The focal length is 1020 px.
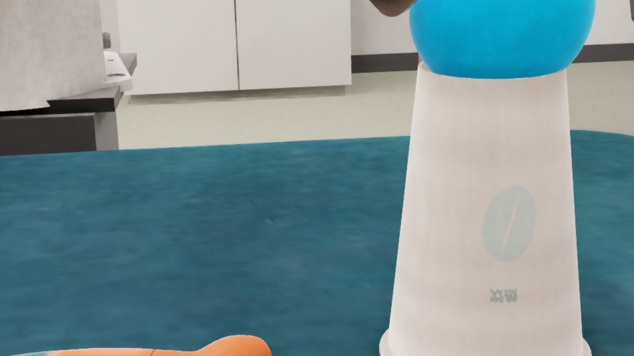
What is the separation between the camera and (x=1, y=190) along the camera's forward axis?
59.3 centimetres

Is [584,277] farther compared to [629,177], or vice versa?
[629,177]

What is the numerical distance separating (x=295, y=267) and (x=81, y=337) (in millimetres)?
108

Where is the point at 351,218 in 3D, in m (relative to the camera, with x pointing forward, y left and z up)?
(0.530, -0.018, -0.021)

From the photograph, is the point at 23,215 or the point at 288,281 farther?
the point at 23,215

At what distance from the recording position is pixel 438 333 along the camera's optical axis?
347 millimetres

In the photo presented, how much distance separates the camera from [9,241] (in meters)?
0.510

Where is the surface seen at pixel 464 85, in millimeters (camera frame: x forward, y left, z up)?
(328, -47, 30)

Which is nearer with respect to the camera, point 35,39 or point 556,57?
point 556,57

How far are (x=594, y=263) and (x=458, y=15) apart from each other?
0.607 ft

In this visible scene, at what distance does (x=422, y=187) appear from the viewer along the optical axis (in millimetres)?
346

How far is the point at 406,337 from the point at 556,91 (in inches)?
3.93

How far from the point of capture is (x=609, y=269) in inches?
17.93

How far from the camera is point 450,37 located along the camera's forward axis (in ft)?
1.073

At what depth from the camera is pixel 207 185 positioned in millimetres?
591

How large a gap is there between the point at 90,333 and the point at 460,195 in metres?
0.163

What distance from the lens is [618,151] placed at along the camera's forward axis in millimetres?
639

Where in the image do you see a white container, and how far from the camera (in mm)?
(520, 271), 337 mm
